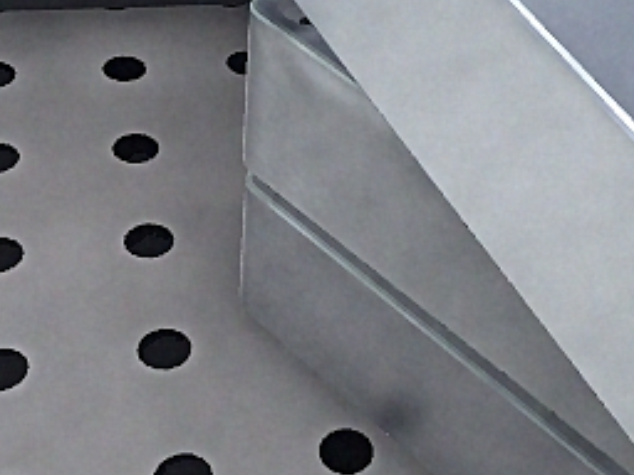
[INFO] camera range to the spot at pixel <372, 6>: 18 cm
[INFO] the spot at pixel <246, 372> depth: 26 cm
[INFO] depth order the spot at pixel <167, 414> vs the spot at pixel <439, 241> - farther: the spot at pixel <167, 414>
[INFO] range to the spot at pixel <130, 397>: 25 cm
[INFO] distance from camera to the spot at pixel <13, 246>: 29 cm
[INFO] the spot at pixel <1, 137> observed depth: 31 cm
